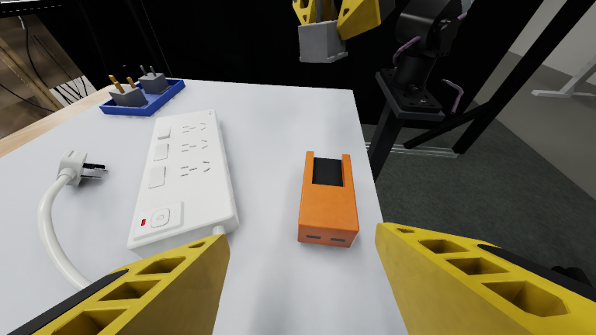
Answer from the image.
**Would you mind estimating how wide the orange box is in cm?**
Approximately 5.1 cm.

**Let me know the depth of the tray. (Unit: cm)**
Approximately 39.9 cm.

